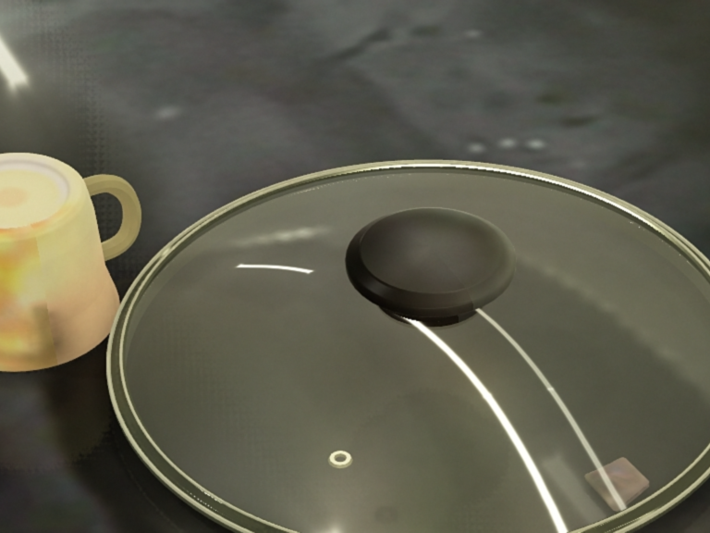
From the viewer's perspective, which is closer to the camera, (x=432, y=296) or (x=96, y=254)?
(x=432, y=296)

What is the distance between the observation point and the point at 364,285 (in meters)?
0.787

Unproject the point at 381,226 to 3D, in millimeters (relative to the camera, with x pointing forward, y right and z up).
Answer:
(811, 9, 14)

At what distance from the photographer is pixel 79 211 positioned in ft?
2.678

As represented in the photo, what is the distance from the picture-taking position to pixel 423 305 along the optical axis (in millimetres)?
777

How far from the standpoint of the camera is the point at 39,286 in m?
0.813

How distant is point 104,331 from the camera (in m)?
0.841

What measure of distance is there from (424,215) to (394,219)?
0.037 feet

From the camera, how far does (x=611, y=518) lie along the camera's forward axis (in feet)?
2.442

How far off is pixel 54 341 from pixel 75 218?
1.86 inches

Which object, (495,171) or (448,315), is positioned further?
(495,171)

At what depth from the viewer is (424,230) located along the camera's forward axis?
2.648 ft

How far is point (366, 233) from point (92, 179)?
112mm

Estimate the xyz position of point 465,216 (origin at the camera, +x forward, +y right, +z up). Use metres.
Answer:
(0.815, 0.040, 0.018)

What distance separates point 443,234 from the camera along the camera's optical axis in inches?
31.69

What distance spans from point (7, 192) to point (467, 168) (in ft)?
0.643

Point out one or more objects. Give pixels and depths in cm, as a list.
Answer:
- large glass lid [532,391]: 77.3 cm
